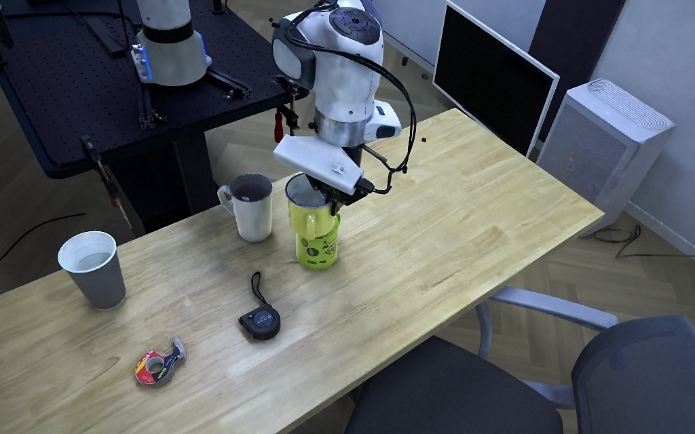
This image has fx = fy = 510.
range to the tall mug at (258, 210): 1.0 m
the gray paper cup at (87, 252) camera range: 0.9 m
camera-to-tape dispenser at (163, 373) distance: 0.9 m
point (156, 20) to the tape dispenser at (163, 373) straight line: 0.8 m
the screen at (468, 74) ↔ the tall mug at (258, 210) distance: 1.7 m
